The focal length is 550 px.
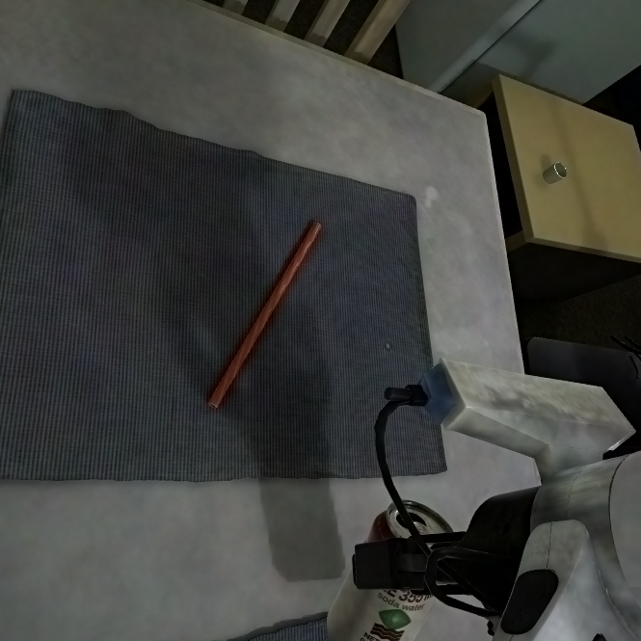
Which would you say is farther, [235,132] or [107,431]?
[235,132]

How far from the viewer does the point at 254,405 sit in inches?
19.87

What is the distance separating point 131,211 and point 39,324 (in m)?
0.130

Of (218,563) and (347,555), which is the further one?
(347,555)

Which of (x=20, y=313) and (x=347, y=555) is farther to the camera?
(x=347, y=555)

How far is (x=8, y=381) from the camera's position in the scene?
16.13 inches

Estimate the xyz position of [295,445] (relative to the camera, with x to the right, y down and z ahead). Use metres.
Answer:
(-0.023, 0.116, 0.514)

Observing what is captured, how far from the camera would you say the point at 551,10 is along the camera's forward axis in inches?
58.64

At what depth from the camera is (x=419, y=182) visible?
2.305 feet

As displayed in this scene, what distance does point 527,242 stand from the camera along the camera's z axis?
4.687 feet

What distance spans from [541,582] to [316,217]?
0.432 meters

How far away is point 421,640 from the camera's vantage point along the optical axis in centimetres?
52.9

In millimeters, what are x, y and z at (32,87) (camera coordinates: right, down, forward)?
(-256, -207, 482)

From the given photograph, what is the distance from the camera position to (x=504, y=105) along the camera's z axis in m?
1.500

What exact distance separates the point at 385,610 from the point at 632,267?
1633 millimetres

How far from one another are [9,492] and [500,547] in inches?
13.08

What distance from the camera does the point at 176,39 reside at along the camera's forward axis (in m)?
0.574
